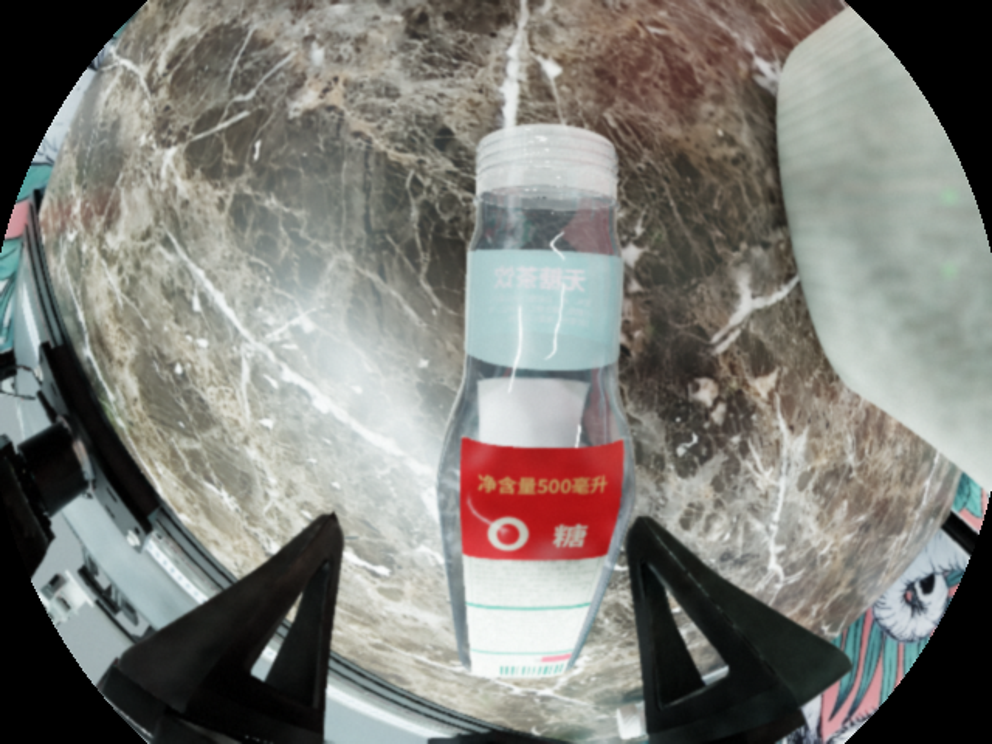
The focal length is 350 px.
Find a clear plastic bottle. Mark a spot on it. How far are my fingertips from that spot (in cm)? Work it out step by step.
Where the fingertips would meet: pixel (485, 539), depth ≈ 9.9 cm
Clear plastic bottle: pixel (537, 254), depth ≈ 7.1 cm
Forward = object depth − fingertip depth = 7.1 − 9.9 = -2.8 cm
Right of the fingertips ≈ 1.2 cm
Down from the fingertips ≈ -7.6 cm
Total distance = √(forward² + right² + down²) = √((-2.8)² + 1.2² + (-7.6)²) = 8.2 cm
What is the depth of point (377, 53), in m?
0.094
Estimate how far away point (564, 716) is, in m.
0.244
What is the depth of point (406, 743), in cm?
30.9
